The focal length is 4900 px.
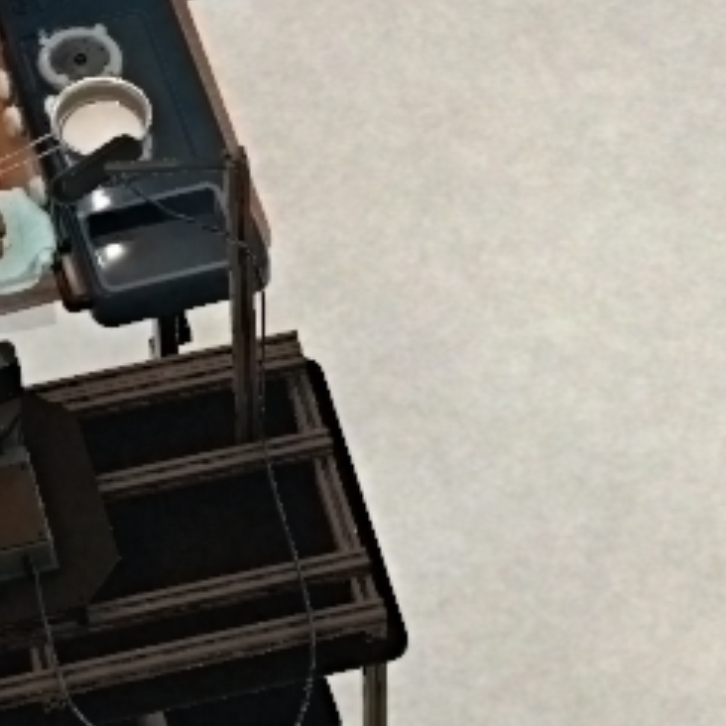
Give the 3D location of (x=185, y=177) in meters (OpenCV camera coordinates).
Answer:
(-0.170, -0.178, 4.699)

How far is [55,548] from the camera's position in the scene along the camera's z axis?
14.590 feet

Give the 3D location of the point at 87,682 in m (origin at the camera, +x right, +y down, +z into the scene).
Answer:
(-0.248, 0.288, 4.411)

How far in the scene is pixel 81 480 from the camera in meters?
4.497

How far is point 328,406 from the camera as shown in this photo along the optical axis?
463.4 centimetres

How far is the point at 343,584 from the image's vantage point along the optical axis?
4507 millimetres

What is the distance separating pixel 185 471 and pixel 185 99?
0.419m

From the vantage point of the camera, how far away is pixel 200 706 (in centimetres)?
463.6

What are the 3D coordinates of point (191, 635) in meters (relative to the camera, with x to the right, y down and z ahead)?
(-0.156, 0.249, 4.474)

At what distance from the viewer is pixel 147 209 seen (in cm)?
468.8

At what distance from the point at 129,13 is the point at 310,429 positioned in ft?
1.647

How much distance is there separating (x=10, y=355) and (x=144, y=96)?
39.0 centimetres

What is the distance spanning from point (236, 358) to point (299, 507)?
177mm

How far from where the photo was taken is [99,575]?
4.426m

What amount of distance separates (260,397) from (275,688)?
307 mm

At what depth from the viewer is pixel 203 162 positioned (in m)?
4.260

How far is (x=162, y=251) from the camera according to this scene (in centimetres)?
468.5

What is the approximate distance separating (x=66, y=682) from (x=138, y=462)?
11.18 inches
